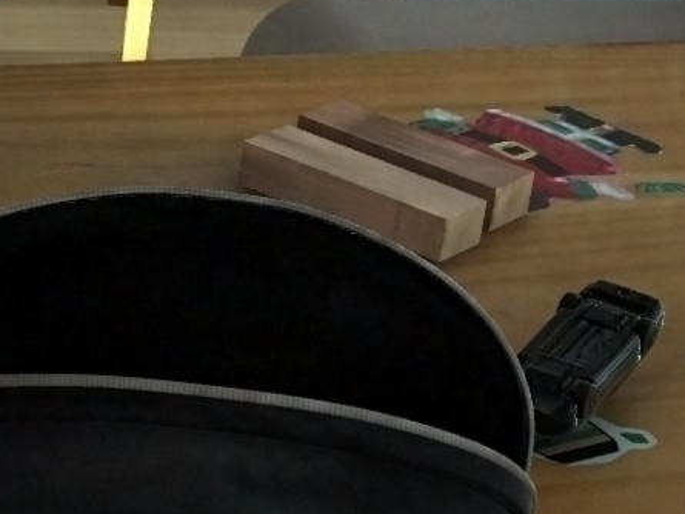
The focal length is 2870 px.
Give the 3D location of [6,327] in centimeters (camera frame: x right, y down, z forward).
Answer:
(-8.1, 1.7, 69.4)

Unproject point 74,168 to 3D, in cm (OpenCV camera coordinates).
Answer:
(-8.3, -2.7, 89.3)

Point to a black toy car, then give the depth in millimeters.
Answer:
[567, 382], 762 millimeters

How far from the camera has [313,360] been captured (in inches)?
27.45

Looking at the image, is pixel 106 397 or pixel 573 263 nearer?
pixel 106 397

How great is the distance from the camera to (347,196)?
0.879 metres

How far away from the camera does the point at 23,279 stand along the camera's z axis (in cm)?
69.3

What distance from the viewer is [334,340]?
697 mm

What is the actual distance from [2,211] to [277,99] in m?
0.327

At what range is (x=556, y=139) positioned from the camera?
986 mm

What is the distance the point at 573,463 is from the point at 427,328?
8.2cm

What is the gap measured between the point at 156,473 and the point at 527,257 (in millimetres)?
298

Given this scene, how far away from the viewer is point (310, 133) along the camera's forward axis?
0.910 m

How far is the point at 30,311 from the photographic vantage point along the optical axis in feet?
2.278

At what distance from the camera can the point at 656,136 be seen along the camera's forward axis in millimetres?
1005

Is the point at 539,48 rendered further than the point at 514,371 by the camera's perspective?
Yes

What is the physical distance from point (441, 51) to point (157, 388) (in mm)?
466

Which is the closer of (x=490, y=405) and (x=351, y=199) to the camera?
(x=490, y=405)
